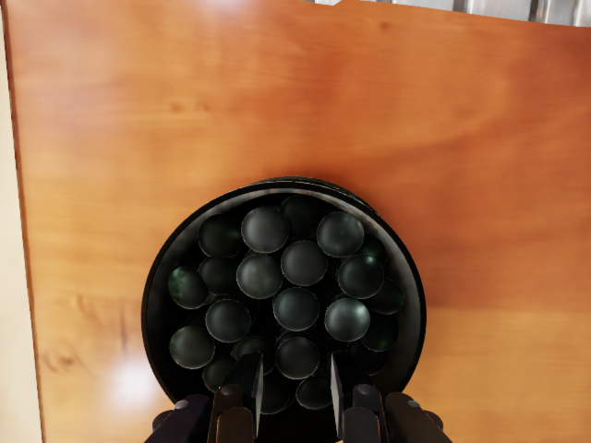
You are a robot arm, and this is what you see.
how much further forward from the gripper tips to the point at (476,234)
Answer in mm. Return JSON. Answer: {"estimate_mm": 53}
Give the straight-line distance between the point at (429,311) and the tool tip. Answer in mm. Return JSON. Answer: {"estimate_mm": 94}
Work out how far left or right the point at (476,234) is from the claw. Answer in mm. Return JSON. Positive means right. Answer: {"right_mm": 102}
How far sideways must you move the gripper to be aligned with the point at (544,316)? Answer in mm. Return JSON. Count right as positive. Answer: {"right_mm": 146}
remaining end effector advance to the point at (544,316)? Answer in mm. Return JSON. Answer: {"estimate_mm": 53}
